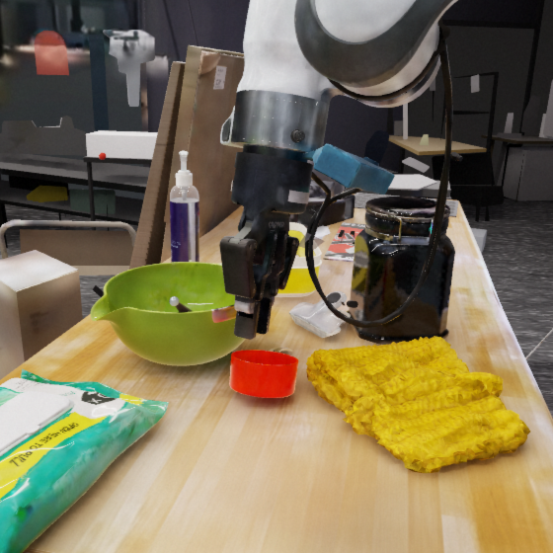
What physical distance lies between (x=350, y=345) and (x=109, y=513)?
40.2 cm

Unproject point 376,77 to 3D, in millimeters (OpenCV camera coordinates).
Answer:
(72, -143, 440)

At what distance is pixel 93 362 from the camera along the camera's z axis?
715 millimetres

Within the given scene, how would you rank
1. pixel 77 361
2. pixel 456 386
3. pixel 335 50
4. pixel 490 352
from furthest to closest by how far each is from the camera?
pixel 490 352
pixel 77 361
pixel 456 386
pixel 335 50

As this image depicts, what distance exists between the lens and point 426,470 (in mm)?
534

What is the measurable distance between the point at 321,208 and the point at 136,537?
0.38 meters

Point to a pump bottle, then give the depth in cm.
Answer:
(185, 188), 97.5 cm

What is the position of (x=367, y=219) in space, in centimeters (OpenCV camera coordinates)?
(11.9, -7.4, 79.4)

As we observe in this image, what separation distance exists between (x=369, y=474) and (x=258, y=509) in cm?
10.9

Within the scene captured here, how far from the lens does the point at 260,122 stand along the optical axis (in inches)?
21.16

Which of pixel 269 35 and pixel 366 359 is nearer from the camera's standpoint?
pixel 269 35

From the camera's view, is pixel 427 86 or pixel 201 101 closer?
pixel 427 86

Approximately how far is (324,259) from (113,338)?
49.3 cm

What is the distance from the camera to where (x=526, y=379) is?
0.71m

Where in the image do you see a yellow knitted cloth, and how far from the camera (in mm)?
[413, 410], 599 mm

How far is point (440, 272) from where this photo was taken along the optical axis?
0.77m

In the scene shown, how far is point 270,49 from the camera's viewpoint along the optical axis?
1.741ft

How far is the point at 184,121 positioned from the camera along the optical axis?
3.702 feet

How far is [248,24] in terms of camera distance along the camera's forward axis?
0.55 m
